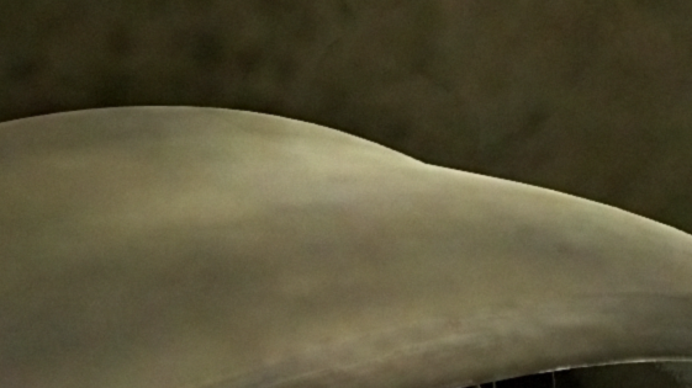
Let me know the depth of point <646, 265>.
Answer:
around 7.1 centimetres
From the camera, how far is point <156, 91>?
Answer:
around 13.7 centimetres
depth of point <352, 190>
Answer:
around 7.4 centimetres
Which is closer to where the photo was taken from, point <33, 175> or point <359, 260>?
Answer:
point <359, 260>
